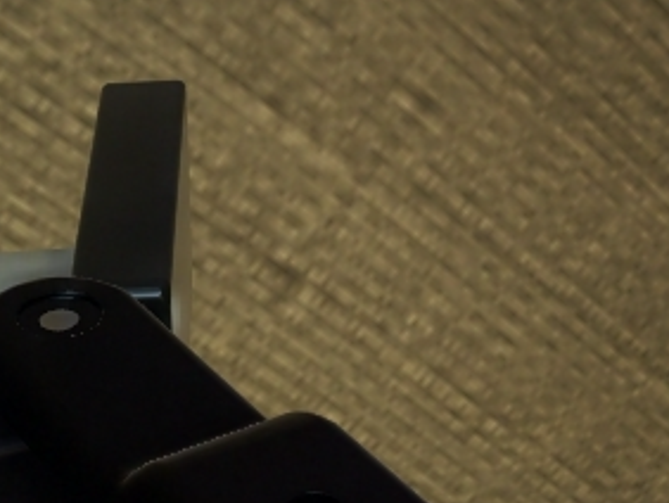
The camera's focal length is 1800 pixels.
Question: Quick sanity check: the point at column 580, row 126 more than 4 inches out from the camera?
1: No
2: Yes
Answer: 2

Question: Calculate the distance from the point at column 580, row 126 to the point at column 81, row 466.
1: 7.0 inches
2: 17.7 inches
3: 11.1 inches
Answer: 1

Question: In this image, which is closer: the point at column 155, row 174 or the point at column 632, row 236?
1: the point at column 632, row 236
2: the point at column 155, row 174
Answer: 2

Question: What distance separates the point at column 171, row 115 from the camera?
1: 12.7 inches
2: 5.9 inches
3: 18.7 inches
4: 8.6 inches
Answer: 2

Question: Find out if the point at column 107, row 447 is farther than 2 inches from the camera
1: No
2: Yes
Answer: 2

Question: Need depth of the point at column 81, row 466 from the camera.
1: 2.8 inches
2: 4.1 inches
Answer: 2

